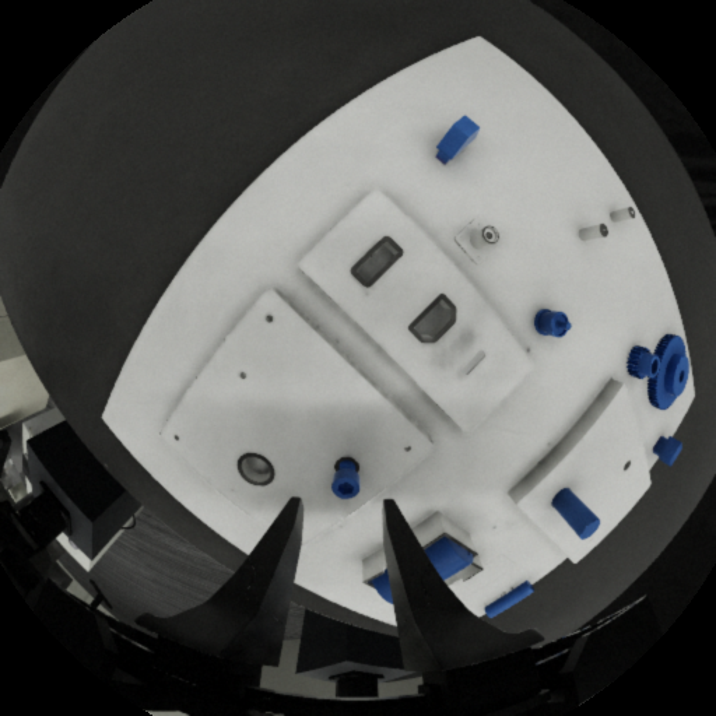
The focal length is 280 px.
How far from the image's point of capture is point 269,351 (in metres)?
0.125

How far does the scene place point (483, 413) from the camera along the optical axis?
0.131m

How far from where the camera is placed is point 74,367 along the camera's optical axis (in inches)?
5.60

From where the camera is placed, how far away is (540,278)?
0.126m

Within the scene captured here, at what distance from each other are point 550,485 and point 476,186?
0.178 m

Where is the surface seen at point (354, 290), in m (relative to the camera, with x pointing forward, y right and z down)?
(0.120, -0.002, -0.029)

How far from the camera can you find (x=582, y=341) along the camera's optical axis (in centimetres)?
13.3

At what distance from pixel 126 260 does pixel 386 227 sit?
0.518ft

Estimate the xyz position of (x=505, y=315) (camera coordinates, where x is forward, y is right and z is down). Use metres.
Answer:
(0.130, 0.075, -0.022)

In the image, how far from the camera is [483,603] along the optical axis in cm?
18.1

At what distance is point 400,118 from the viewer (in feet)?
0.361

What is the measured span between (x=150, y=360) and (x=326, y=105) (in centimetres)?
17.6

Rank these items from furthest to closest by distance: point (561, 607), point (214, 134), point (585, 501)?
point (561, 607)
point (585, 501)
point (214, 134)

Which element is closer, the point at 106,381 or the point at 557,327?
the point at 557,327

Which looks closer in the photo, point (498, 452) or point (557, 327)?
point (557, 327)

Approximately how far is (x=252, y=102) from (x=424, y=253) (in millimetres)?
139

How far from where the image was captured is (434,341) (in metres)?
0.124

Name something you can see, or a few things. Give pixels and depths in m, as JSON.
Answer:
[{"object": "small blue fastener", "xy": [351, 487], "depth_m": 0.124}, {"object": "blue short cylinder", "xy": [558, 325], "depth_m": 0.116}, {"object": "blue rod", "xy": [518, 596], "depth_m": 0.166}, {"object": "blue peg", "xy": [578, 520], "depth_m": 0.111}, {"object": "large blue gear", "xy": [669, 375], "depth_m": 0.123}, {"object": "small blue block", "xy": [459, 133], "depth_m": 0.090}]
